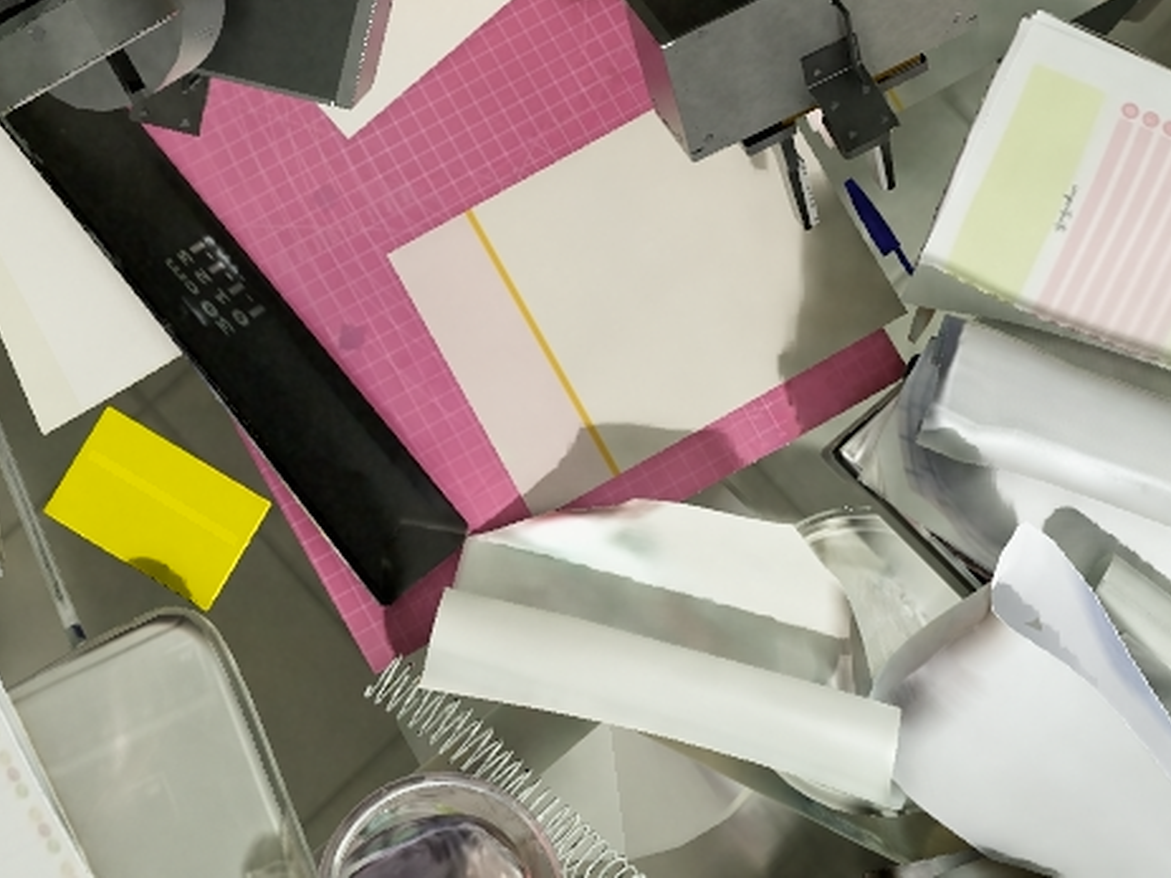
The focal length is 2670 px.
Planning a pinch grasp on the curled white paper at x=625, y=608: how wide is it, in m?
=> Roughly 0.10m.
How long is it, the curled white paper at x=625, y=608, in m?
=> Probably 0.20m.
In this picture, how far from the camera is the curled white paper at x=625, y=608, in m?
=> Approximately 1.28m.
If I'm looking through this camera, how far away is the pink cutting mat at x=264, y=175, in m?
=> Around 1.33m.
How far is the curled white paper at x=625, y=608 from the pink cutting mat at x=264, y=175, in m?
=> approx 0.28m
